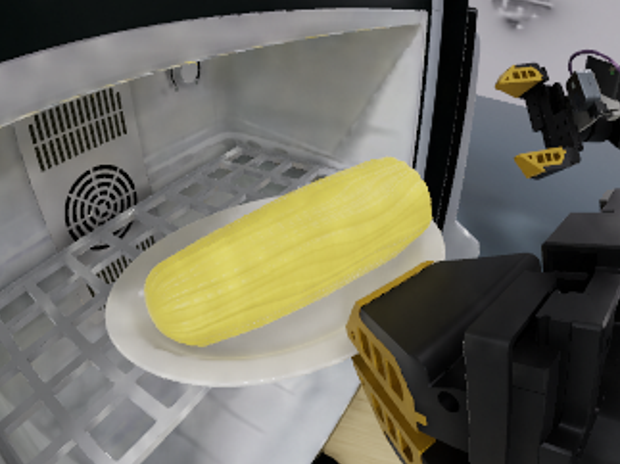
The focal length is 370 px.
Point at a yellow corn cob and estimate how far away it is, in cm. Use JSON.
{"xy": [306, 263], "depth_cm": 15.0}
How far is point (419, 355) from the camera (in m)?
0.071
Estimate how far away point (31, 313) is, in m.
0.182
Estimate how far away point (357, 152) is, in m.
0.348
